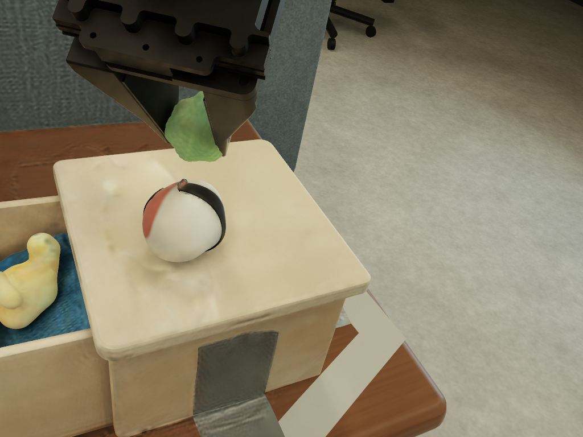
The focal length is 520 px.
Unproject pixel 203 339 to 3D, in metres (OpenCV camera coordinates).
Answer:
(-0.046, 0.063, 0.273)

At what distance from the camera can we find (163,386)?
28.5 cm

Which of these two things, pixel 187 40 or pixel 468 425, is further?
pixel 468 425

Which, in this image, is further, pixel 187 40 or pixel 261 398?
pixel 261 398

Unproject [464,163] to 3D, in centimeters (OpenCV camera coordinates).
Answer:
(64.6, -20.5, 196.2)

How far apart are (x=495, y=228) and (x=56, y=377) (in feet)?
5.297

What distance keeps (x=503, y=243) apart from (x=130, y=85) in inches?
62.36

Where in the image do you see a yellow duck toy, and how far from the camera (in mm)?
(34, 289), 287 mm

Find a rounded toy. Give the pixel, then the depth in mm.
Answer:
(183, 210), 255 mm

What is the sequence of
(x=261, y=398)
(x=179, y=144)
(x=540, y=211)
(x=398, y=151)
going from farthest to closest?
(x=398, y=151)
(x=540, y=211)
(x=261, y=398)
(x=179, y=144)

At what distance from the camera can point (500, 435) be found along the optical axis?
1.108m

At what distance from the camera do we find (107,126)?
54.6cm

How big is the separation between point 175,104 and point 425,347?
1115 millimetres

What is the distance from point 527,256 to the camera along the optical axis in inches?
62.76

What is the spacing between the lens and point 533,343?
4.343ft

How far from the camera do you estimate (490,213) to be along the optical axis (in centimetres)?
174.0

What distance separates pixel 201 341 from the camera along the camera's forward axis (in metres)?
0.273

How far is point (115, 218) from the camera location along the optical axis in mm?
296

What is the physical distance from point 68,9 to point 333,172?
1592 millimetres
